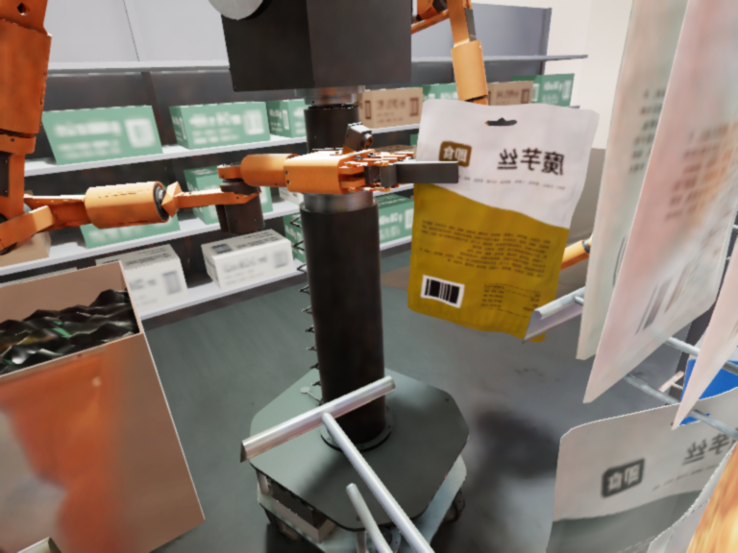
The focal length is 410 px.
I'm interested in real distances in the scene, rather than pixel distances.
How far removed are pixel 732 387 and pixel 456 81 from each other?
77.7 cm

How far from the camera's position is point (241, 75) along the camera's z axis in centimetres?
65.6

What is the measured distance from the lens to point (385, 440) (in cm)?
101.1

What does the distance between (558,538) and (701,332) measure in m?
0.642

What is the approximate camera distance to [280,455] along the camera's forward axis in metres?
0.986

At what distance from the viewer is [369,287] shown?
836mm

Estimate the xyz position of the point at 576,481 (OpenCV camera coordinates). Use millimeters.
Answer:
(133, 132, 266)

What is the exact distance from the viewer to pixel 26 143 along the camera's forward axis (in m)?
0.494

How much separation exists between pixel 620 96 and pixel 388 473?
929mm

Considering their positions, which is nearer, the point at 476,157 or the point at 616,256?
the point at 616,256

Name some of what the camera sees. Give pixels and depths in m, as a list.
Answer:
- metal display hook rack (356, 455): 0.185 m

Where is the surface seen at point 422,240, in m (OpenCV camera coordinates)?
(0.061, -0.041, 0.475)

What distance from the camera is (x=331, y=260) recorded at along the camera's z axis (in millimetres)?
791

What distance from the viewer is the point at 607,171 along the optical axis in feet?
0.525

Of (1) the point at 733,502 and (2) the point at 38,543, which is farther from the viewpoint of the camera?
(2) the point at 38,543

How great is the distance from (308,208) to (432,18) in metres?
0.537

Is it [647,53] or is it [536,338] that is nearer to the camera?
[647,53]

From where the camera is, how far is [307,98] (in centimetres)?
71.4
